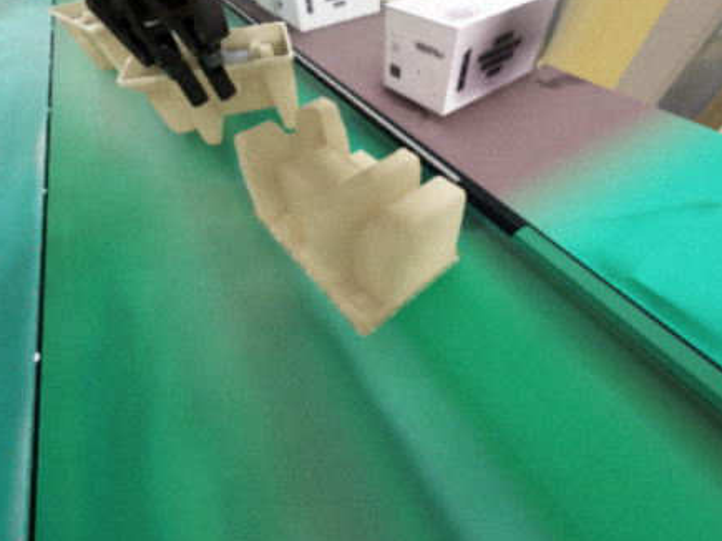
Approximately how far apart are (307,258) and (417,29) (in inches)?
14.37

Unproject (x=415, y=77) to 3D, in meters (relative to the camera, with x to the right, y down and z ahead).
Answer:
(0.086, -0.304, 0.438)

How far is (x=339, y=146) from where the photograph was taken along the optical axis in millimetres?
327

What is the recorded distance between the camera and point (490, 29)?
379mm

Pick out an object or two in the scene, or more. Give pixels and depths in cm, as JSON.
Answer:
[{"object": "tan tray", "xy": [382, 259], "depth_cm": 21.8}, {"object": "closed white box", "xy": [467, 40], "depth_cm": 36.8}]

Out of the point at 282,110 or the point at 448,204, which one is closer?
the point at 448,204

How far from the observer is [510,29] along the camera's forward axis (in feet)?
1.32

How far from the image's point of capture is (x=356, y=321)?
266mm

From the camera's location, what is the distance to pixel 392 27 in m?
0.42

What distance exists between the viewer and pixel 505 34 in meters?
0.40

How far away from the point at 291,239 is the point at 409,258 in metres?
0.14

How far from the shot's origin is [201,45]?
25.7 cm

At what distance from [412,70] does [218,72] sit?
0.960 ft

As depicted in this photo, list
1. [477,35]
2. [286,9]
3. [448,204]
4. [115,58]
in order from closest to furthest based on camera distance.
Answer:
[448,204] < [477,35] < [115,58] < [286,9]

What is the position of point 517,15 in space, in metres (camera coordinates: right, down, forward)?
(0.221, -0.362, 0.392)

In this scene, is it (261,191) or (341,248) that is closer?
(341,248)

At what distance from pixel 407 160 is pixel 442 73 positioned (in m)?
0.26

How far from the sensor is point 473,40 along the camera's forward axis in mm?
375
